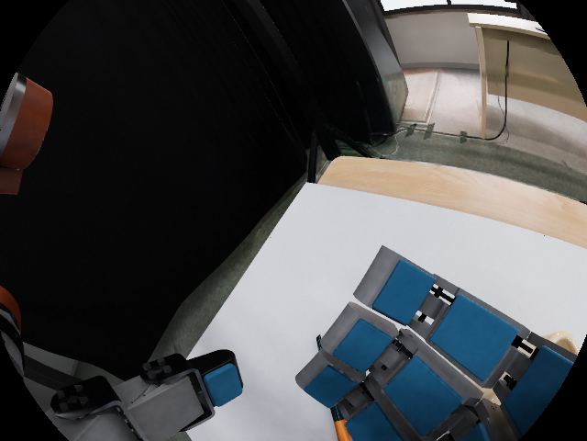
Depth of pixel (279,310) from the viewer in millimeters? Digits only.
273

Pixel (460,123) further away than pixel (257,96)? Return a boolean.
true

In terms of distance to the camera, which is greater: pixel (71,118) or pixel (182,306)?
pixel (182,306)

